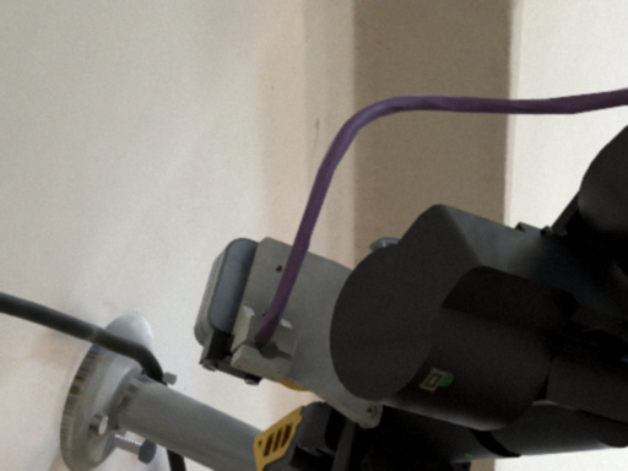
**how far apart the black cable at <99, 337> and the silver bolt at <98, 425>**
around 51 millimetres

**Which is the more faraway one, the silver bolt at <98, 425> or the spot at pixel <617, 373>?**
the silver bolt at <98, 425>

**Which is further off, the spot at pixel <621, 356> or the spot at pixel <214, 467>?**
the spot at pixel <214, 467>

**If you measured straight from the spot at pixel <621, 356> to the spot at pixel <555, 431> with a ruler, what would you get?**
around 37 millimetres

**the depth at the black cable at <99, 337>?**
around 980 millimetres

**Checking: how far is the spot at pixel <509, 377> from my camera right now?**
around 812 millimetres

